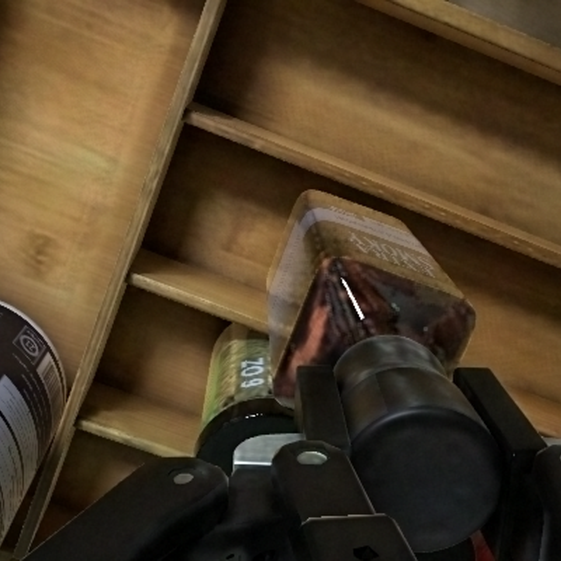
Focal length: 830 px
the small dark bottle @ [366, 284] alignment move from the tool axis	0.1 in to the left, then 0.8 in up
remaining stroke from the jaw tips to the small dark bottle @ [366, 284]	0.7 in
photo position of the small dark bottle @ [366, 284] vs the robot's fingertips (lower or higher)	higher
